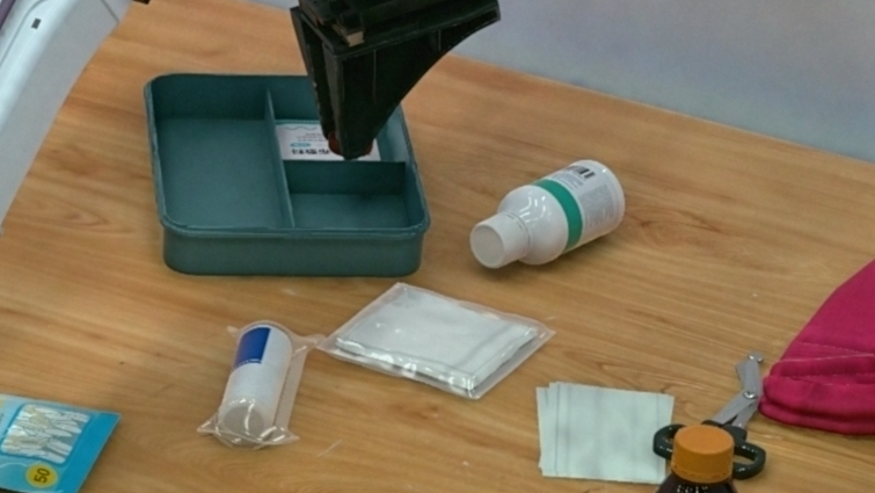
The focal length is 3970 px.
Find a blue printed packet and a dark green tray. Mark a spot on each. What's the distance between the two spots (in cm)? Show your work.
Blue printed packet: at (29, 459), depth ≈ 202.0 cm
Dark green tray: at (351, 224), depth ≈ 230.5 cm
Offset in the image plane ≈ 20.2 cm
Depth offset = 230.5 - 202.0 = 28.5 cm
Straight-line distance = sqrt(offset in the image plane^2 + depth offset^2) = sqrt(20.2^2 + 28.5^2) = 34.9 cm
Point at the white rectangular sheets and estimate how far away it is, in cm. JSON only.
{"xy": [598, 440], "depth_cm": 208.4}
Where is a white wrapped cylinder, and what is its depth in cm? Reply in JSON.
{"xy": [234, 421], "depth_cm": 205.2}
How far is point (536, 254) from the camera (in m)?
2.26
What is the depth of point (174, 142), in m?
2.39
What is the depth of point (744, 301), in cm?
224.9
